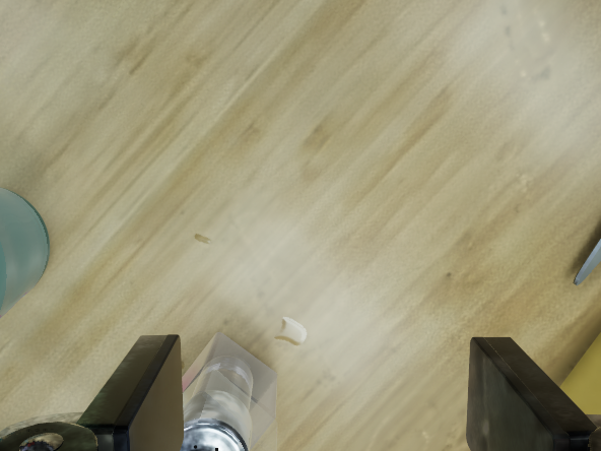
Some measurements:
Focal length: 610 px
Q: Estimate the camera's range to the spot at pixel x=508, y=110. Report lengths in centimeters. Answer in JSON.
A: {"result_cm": 28.4}
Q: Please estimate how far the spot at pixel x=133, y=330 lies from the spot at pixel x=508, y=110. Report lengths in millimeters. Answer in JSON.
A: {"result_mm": 207}
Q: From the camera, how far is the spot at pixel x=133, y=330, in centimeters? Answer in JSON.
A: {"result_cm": 29.3}
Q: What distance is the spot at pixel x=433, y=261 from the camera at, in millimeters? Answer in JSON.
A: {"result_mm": 292}
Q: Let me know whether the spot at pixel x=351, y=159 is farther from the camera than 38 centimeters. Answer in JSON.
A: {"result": false}
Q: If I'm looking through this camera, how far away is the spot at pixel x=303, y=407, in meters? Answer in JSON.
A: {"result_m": 0.299}
